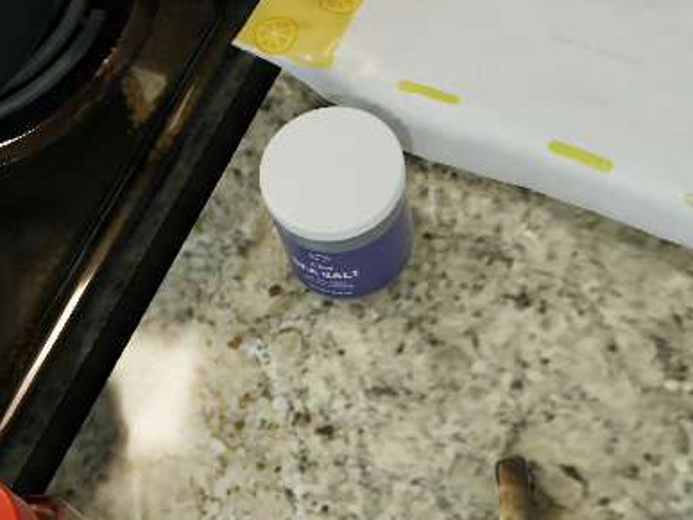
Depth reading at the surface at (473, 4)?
672 mm
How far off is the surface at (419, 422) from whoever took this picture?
637 mm
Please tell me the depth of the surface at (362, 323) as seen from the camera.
664 mm
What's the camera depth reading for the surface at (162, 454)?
647 mm
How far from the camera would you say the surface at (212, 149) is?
699 mm
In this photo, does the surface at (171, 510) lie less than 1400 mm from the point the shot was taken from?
yes
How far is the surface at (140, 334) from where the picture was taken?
677 mm
